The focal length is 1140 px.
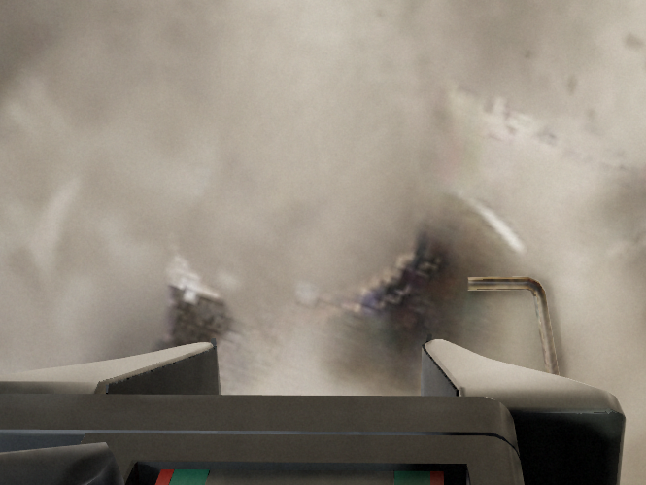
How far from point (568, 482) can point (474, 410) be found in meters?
0.02

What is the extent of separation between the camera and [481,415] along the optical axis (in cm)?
12.6

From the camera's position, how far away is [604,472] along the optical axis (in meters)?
0.13

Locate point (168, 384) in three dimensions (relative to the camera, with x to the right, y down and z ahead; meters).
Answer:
(-0.023, 0.021, 0.171)

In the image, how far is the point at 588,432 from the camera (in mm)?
132

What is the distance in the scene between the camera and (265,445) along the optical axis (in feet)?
0.40

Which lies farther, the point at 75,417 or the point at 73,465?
the point at 75,417

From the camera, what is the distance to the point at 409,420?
0.12m

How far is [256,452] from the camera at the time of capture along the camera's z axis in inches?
4.71

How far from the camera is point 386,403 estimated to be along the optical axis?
0.424ft

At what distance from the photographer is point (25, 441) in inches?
4.97

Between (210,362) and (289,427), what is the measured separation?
3.01 inches

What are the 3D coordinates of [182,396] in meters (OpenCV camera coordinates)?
(-0.016, 0.018, 0.133)

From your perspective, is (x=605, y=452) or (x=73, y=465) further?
(x=605, y=452)

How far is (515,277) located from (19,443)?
31.3 centimetres

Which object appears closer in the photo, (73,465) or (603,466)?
(73,465)

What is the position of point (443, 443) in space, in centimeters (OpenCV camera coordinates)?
(1.3, 2.1, 12.0)

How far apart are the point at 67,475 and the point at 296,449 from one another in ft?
0.24

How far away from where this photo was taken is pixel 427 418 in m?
0.13
